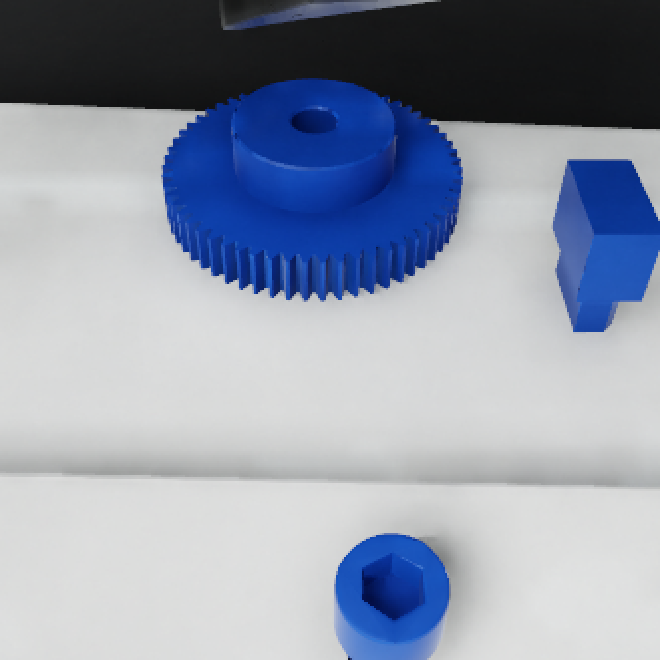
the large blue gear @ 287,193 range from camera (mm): 166
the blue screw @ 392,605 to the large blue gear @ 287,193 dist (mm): 88
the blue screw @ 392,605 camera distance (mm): 100
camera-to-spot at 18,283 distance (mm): 169
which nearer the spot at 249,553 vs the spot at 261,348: spot at 249,553
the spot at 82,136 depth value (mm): 202
